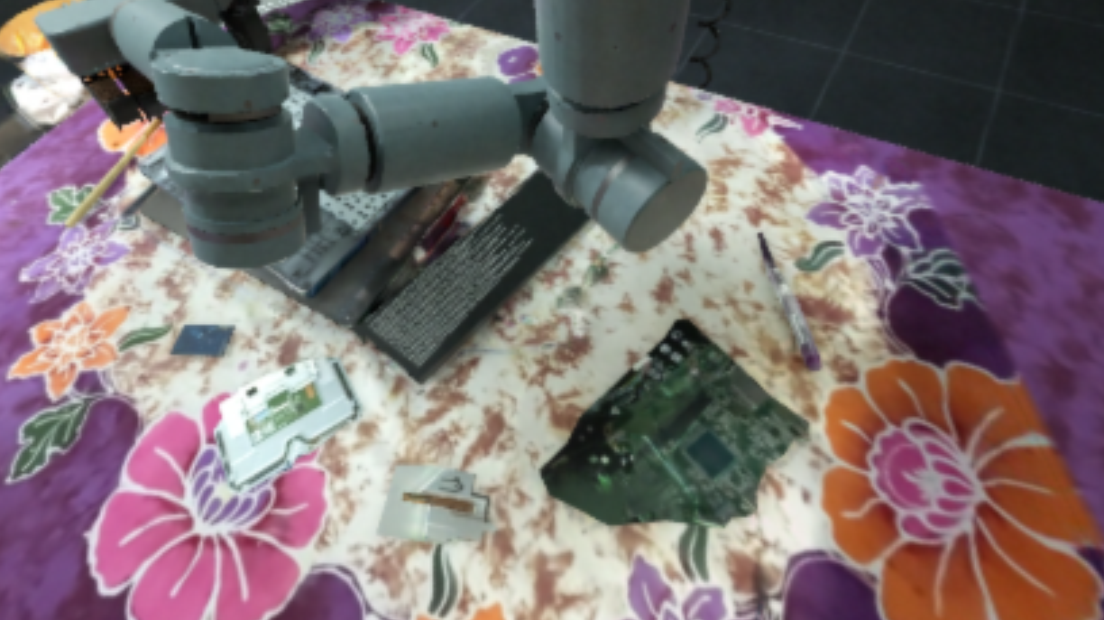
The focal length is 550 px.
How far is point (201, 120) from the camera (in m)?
0.266
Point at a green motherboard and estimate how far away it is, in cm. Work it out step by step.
Position in the image: (677, 453)
Endpoints: (616, 524), (746, 371)
Size in pixels = sqrt((746 - 616)^2 + (524 - 371)^2) = 201 px
Real size: about 16.0 cm
Distance from the camera = focal length * real size / size in pixels = 550 * 16.0 / 201 = 43.8 cm
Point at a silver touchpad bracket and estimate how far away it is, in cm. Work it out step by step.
Position in the image: (296, 391)
Endpoints: (219, 452), (351, 382)
Size in pixels = sqrt((351 - 219)^2 + (452 - 382)^2) = 149 px
Real size: about 12.1 cm
Distance from the camera = focal length * real size / size in pixels = 550 * 12.1 / 149 = 44.7 cm
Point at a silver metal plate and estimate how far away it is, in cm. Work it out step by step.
Position in the image: (453, 502)
Endpoints: (387, 497), (489, 512)
Size in pixels = sqrt((489 - 387)^2 + (512 - 497)^2) = 103 px
Real size: about 8.0 cm
Distance from the camera = focal length * real size / size in pixels = 550 * 8.0 / 103 = 42.7 cm
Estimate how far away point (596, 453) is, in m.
0.426
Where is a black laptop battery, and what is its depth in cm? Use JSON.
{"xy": [529, 223], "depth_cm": 54.6}
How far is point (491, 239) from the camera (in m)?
0.539
